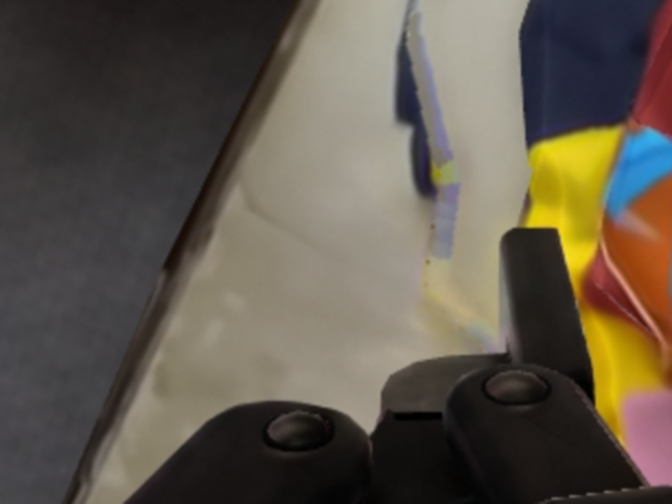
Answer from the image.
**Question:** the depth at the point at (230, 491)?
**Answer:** Close to 11.1 cm.

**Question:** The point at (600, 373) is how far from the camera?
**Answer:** Looks like 26.7 cm.

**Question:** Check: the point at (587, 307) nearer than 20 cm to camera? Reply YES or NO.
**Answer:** NO

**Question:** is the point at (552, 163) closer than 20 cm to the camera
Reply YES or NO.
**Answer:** NO

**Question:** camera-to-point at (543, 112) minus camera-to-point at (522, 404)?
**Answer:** It's 14.0 cm farther away.

